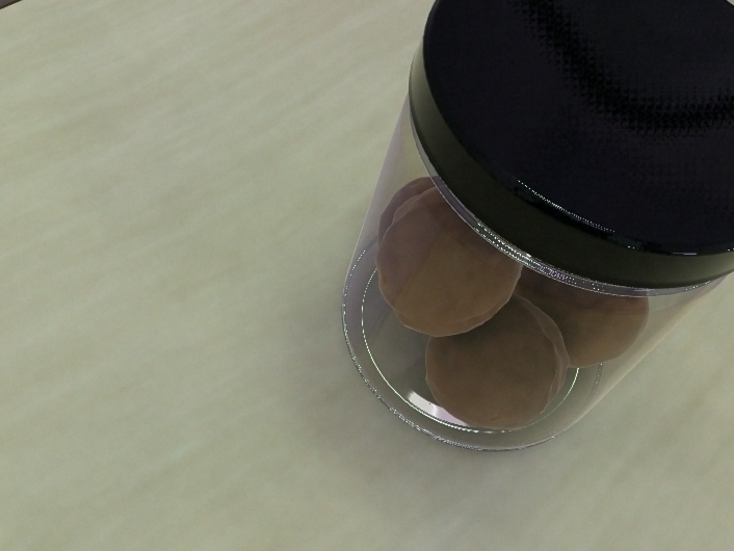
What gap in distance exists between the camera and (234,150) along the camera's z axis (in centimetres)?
27.7

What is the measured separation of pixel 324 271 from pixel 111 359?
2.61 inches

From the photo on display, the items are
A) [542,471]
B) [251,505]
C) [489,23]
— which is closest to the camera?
[489,23]

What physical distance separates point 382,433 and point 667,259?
10.5 cm

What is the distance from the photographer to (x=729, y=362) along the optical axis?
27.1cm

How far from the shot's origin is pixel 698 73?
179 millimetres

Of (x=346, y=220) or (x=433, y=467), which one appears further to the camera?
(x=346, y=220)

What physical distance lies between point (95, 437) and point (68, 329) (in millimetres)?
32

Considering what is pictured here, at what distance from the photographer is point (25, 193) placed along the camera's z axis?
0.831 ft

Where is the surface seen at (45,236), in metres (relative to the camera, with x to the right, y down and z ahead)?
(-0.091, -0.011, 0.247)

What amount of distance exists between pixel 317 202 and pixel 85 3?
0.361ft

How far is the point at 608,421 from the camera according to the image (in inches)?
9.91

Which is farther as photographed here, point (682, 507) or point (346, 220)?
point (346, 220)

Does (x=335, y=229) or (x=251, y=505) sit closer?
(x=251, y=505)

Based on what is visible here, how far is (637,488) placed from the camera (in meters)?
0.242

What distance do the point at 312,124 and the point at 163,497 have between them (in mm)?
133

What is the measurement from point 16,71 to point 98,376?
11.1 cm

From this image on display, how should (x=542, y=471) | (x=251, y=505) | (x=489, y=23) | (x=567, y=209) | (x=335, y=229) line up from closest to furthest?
(x=567, y=209) → (x=489, y=23) → (x=251, y=505) → (x=542, y=471) → (x=335, y=229)

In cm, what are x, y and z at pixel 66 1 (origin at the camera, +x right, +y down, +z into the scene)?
(-10.3, -9.3, 29.7)

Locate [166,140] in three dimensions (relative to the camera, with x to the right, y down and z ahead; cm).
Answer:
(-6.3, -4.2, 27.4)

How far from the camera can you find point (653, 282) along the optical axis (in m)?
0.161

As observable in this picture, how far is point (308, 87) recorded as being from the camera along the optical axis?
0.977ft

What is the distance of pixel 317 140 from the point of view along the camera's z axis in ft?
0.939
